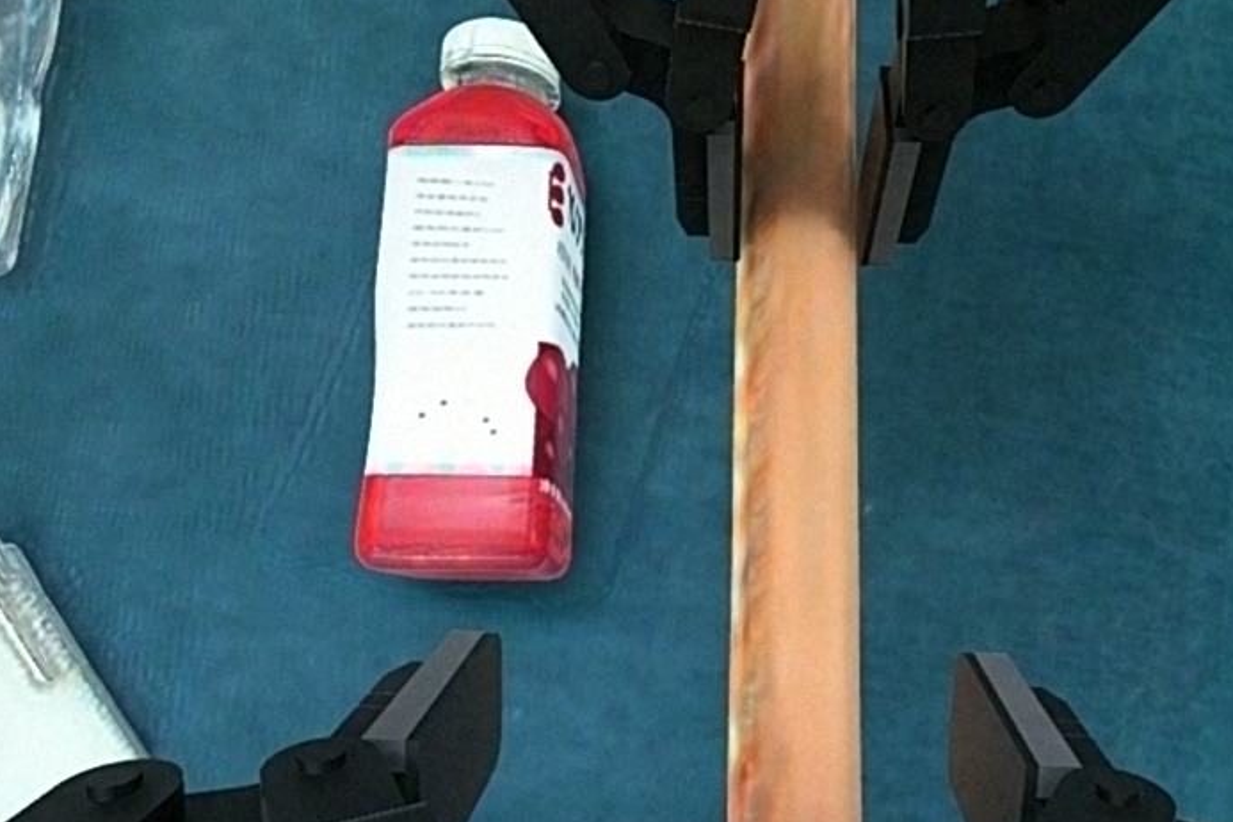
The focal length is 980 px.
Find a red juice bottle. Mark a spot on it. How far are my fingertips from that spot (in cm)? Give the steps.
Where the fingertips would meet: at (727, 699), depth ≈ 15.2 cm
Red juice bottle: at (472, 397), depth ≈ 29.8 cm
Ahead = object depth - fingertip depth = 29.8 - 15.2 = 14.6 cm
Right of the fingertips ≈ -8.2 cm
Down from the fingertips ≈ -5.3 cm
Distance = sqrt(ahead^2 + right^2 + down^2) = sqrt(14.6^2 + (-8.2)^2 + (-5.3)^2) = 17.6 cm
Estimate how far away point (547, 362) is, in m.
0.304
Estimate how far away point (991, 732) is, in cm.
12.9
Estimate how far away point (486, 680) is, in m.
0.142
